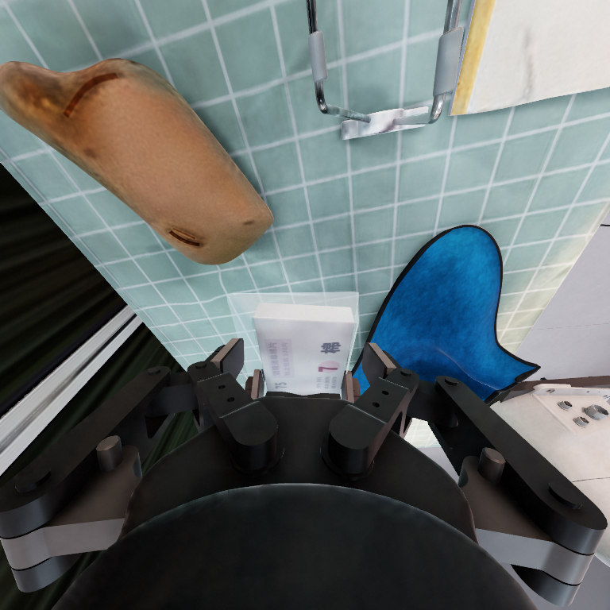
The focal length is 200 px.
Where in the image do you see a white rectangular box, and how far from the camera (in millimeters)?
[287, 327], 150 millimeters

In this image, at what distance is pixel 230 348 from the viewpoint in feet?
0.408

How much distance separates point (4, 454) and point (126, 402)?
1.722 feet

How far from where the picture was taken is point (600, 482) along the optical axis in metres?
0.326

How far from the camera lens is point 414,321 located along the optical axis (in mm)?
300

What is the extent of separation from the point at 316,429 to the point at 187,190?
0.188 meters

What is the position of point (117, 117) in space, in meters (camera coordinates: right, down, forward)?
(-0.122, -0.123, 0.134)

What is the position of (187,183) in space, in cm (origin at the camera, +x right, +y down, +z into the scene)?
(-9.1, -9.4, 15.9)

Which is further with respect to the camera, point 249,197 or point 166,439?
point 166,439

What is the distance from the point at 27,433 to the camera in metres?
0.352

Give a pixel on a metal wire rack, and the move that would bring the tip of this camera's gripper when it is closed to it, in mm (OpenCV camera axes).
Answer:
(364,125), offset (48, -175, 9)

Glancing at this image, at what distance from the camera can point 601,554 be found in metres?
0.304

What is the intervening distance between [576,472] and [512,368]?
0.254 meters

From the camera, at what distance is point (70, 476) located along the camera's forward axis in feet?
0.163

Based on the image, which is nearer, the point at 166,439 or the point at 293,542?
the point at 293,542

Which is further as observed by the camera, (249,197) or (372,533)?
(249,197)

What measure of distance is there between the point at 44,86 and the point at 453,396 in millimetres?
284

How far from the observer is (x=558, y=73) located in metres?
0.158

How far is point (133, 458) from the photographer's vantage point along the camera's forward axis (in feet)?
0.202
